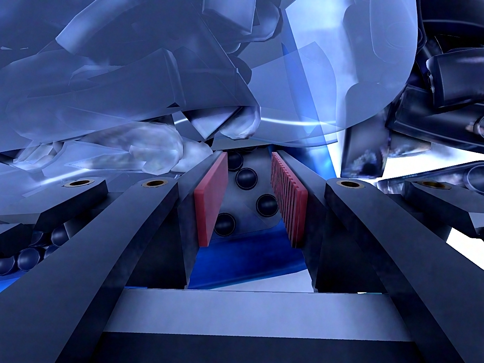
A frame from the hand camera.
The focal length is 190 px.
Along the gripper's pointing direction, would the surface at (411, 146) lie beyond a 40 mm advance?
No.
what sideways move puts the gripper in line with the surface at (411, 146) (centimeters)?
11.6 cm right.
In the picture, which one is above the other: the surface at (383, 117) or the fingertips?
The surface at (383, 117).
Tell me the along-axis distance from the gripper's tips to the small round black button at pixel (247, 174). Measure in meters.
0.011 m.
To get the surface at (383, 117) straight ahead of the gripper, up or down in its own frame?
Up.
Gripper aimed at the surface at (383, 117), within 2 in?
No.
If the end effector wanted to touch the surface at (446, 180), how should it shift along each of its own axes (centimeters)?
14.2 cm right, 1.1 cm down, 1.2 cm forward.
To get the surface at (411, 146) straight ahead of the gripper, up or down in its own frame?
Up.
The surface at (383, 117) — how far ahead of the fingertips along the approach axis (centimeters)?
2.4 cm.
